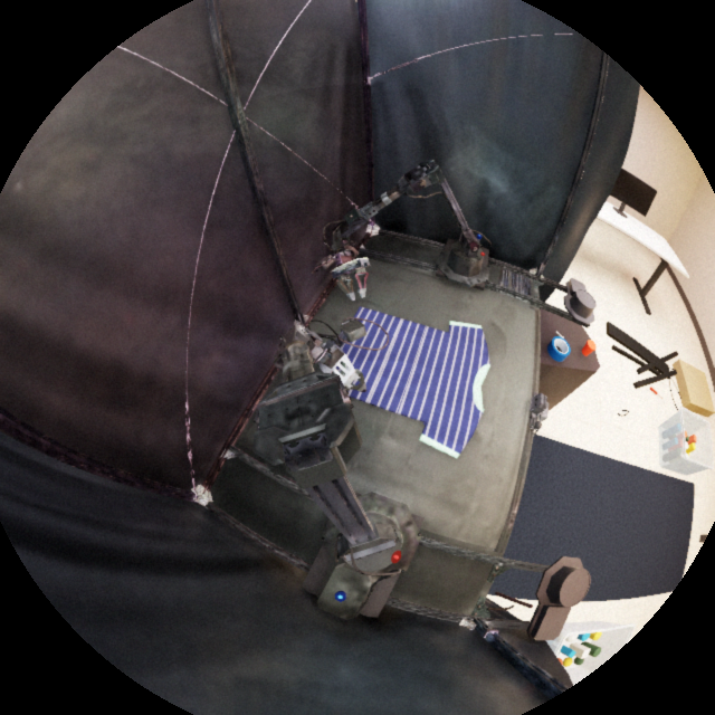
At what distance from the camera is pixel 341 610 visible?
14.79 inches

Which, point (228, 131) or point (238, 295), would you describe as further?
point (238, 295)

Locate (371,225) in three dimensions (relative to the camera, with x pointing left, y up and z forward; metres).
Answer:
(-0.061, 0.582, 1.093)

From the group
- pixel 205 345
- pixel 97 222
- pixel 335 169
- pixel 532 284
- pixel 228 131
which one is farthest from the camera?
pixel 532 284

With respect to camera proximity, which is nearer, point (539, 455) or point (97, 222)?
point (97, 222)

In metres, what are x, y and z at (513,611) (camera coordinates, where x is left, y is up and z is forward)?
(-0.813, -1.326, 0.790)

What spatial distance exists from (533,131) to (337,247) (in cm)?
77.0

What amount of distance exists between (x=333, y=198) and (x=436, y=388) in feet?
2.160

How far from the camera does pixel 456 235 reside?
1.018 meters

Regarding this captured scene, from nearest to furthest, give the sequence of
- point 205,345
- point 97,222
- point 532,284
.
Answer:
1. point 97,222
2. point 205,345
3. point 532,284

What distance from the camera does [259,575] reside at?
0.358m

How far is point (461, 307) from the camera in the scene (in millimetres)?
863

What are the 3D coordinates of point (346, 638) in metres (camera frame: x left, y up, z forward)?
(0.018, -0.478, 0.282)

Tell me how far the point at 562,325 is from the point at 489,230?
0.594 meters

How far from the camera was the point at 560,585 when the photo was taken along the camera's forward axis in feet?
1.085

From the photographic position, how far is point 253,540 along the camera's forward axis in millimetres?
507

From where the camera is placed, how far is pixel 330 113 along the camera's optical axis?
54.1cm

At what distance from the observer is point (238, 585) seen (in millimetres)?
283

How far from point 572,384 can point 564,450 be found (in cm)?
51.7

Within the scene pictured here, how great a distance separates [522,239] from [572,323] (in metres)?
0.558

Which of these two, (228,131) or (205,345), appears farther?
(205,345)

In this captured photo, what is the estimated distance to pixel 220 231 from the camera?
17.04 inches

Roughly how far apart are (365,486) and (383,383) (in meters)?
0.276
